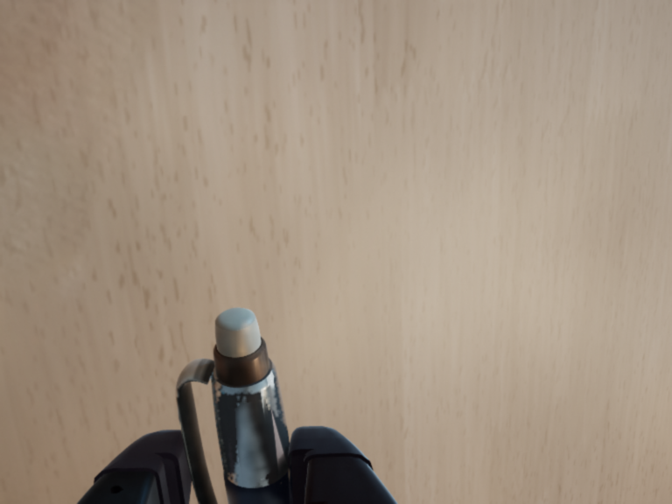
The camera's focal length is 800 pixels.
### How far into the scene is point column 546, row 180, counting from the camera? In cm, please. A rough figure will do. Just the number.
31

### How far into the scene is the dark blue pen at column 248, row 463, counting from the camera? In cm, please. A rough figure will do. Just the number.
11

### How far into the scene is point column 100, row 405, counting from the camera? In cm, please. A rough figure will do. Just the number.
24

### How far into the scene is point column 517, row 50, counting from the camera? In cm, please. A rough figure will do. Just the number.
28

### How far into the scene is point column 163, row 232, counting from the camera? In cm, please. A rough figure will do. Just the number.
24

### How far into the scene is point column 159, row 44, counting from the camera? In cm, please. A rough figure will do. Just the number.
22

